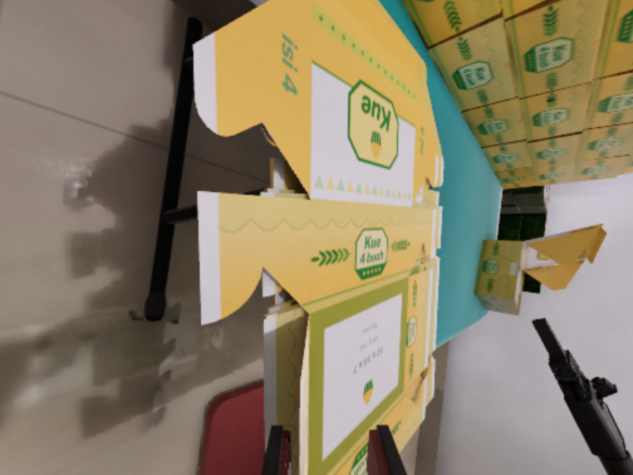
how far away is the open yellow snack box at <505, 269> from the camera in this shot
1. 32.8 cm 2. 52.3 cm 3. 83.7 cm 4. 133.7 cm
2
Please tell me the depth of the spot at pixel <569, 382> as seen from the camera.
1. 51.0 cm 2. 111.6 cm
1
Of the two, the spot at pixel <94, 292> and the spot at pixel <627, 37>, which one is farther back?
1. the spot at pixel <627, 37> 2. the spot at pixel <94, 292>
2
